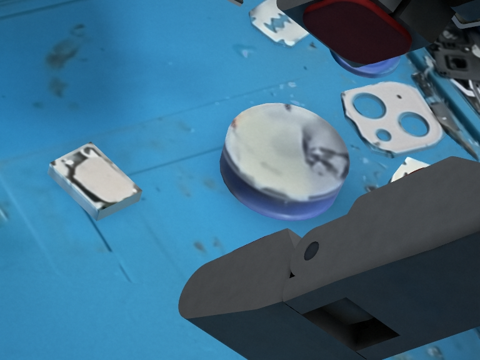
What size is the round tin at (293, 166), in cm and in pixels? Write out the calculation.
Actual span ≈ 4.6 cm
Opposite edges: (226, 133), (339, 189)
Apparent span = √((339 − 226)² + (189 − 133)²) = 126 px
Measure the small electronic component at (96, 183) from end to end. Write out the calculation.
Actual span ≈ 2.9 cm
Opposite edges: (65, 154), (122, 208)
Apparent span = √((122 − 65)² + (208 − 154)²) = 79 px
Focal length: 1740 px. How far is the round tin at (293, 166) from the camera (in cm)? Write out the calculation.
Depth = focal length × actual span ÷ apparent span = 1740 × 4.6 ÷ 126 = 63.5 cm
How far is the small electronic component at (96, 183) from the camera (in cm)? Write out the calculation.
Depth = focal length × actual span ÷ apparent span = 1740 × 2.9 ÷ 79 = 63.9 cm
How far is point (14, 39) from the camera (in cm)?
66.3
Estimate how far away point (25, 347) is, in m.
0.57
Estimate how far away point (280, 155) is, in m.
0.64
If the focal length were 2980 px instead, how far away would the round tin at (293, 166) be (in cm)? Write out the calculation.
Depth = focal length × actual span ÷ apparent span = 2980 × 4.6 ÷ 126 = 108.8 cm
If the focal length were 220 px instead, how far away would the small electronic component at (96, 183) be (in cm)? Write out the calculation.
Depth = focal length × actual span ÷ apparent span = 220 × 2.9 ÷ 79 = 8.1 cm
